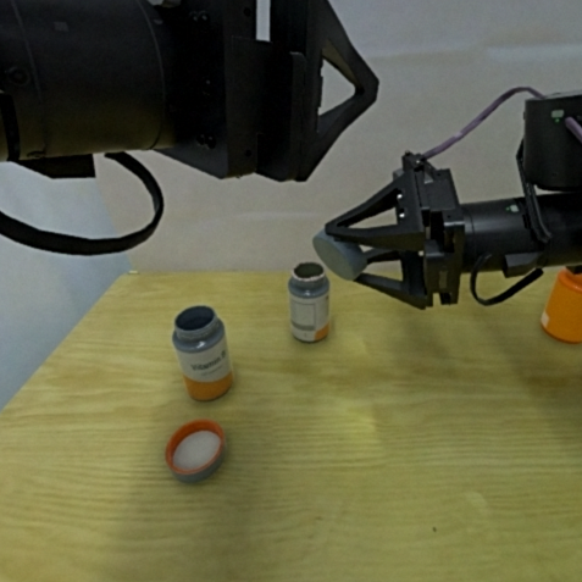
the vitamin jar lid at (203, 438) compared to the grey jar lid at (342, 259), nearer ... the grey jar lid
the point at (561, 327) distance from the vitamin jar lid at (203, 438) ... 0.42 m
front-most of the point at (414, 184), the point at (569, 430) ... the point at (414, 184)
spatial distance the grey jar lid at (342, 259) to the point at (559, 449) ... 0.27 m
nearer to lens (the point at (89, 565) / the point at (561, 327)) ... the point at (89, 565)
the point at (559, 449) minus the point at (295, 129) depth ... 0.21 m
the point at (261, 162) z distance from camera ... 0.15 m
